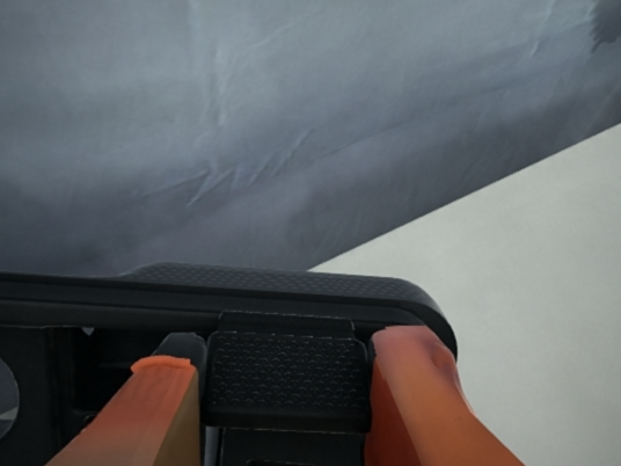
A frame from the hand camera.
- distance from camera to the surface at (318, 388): 113 millimetres
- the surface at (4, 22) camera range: 236 millimetres
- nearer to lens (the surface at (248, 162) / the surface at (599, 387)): the surface at (599, 387)
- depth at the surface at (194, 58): 298 millimetres
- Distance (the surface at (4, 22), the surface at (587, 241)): 285 millimetres
